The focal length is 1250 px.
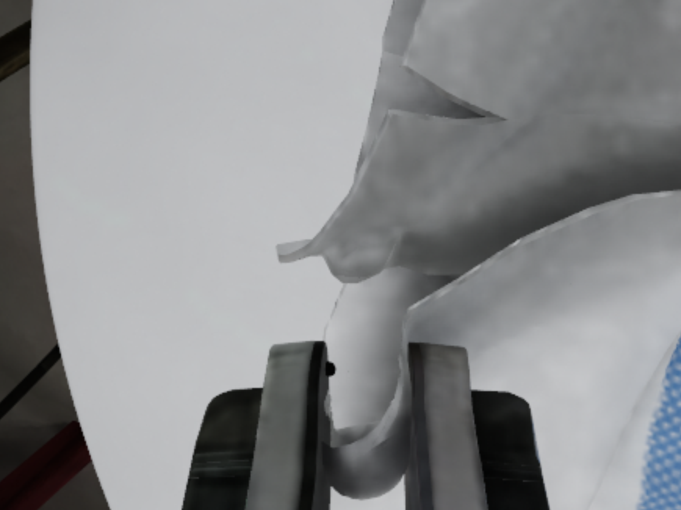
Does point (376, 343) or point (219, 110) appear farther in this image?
point (219, 110)

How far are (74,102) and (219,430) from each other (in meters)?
0.286

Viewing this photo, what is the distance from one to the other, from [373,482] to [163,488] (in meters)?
0.362

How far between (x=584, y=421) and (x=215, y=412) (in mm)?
74

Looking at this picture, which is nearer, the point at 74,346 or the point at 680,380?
the point at 680,380

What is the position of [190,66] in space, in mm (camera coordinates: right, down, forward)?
(-45, -56, 378)

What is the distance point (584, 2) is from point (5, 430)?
1608mm

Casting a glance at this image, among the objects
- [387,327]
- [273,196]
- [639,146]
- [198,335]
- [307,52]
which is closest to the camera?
[639,146]

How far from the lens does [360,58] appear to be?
353mm

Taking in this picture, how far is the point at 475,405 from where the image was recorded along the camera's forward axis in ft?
0.447

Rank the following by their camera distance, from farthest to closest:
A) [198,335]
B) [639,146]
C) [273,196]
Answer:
[198,335], [273,196], [639,146]

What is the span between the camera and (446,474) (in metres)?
0.121

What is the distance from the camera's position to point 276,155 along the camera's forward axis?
382mm

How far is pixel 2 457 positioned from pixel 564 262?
5.326 feet

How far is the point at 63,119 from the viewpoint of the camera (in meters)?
0.408

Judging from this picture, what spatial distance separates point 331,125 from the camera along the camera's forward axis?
36.8 centimetres

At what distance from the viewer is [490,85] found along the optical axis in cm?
12.9

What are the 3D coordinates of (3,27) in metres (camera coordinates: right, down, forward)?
(-0.348, -0.235, 1.312)

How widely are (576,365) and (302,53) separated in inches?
7.91

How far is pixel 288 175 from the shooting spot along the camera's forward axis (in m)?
0.384

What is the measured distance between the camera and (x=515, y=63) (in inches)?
5.12

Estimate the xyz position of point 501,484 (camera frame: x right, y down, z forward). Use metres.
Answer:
(0.016, 0.023, 0.126)

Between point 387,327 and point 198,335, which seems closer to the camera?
point 387,327
